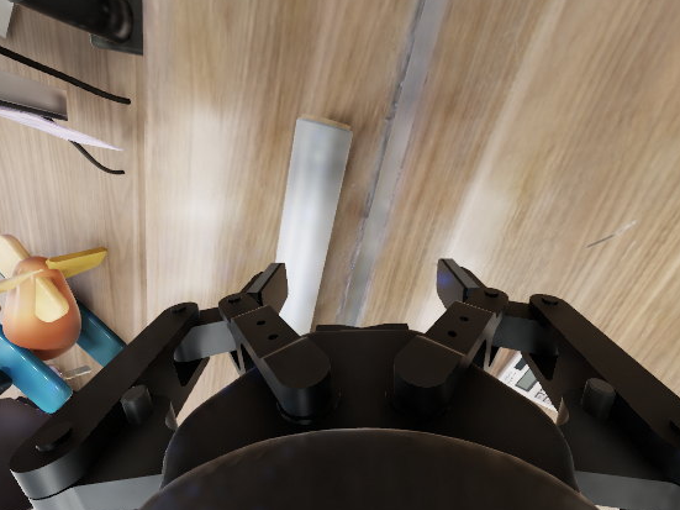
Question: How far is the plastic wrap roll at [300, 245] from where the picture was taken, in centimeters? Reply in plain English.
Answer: Estimated at 23.0 cm.

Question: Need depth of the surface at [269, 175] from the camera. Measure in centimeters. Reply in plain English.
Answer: 26.5 cm, roughly.

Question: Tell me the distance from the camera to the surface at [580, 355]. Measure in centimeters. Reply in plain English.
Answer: 6.8 cm or so.

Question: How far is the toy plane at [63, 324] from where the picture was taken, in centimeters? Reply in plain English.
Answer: It's 39.6 cm away.

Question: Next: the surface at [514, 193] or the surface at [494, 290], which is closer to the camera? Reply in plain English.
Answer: Going with the surface at [494, 290].

